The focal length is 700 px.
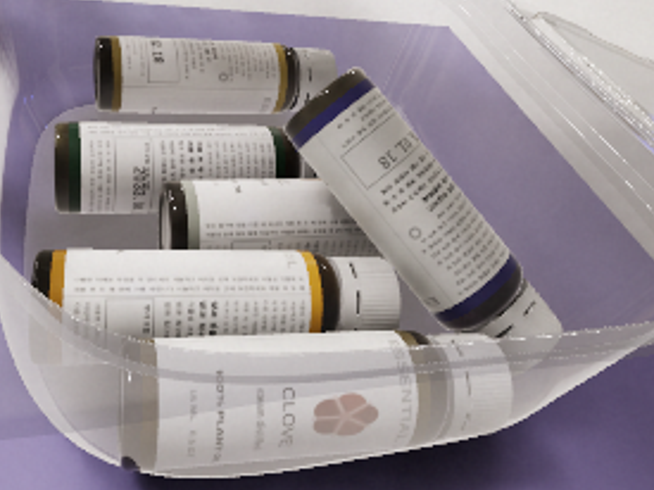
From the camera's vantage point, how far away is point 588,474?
0.540ft

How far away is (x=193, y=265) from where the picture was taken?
14.6cm

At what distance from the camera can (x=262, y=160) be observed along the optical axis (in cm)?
18.3

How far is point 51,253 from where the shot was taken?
141mm

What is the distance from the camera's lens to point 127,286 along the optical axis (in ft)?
0.455

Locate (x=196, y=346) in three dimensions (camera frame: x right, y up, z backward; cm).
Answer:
(-2.5, -1.9, -13.2)

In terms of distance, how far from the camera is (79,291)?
135 millimetres

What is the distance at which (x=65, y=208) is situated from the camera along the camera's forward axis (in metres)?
0.172

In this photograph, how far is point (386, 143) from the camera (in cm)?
15.4

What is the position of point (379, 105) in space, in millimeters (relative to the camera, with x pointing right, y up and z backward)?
(11, 32, -156)

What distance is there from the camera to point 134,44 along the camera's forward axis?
8.15 inches
